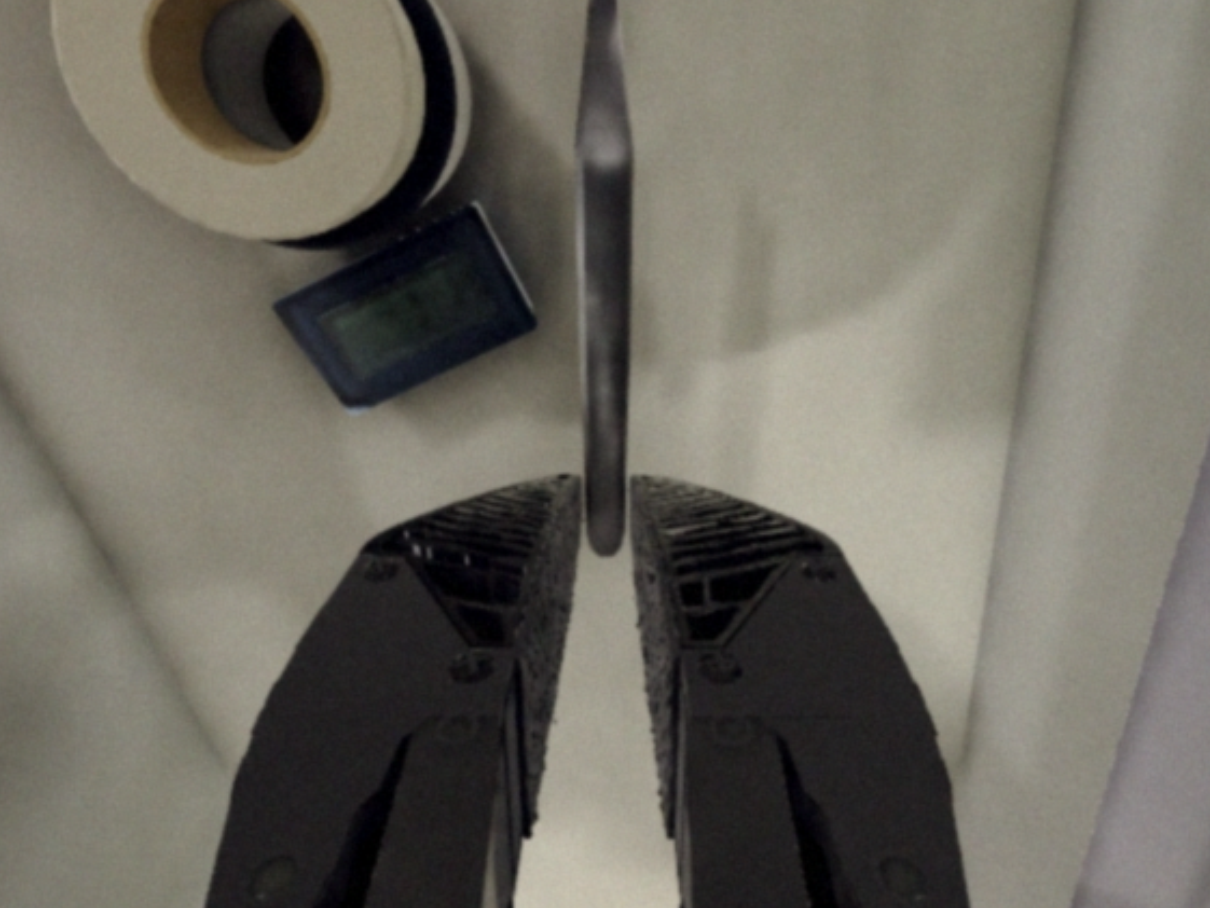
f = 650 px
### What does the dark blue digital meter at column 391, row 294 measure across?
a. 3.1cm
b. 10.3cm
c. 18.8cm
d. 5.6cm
a

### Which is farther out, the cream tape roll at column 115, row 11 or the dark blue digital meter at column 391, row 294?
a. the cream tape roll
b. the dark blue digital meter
b

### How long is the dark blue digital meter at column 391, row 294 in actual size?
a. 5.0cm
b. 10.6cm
a

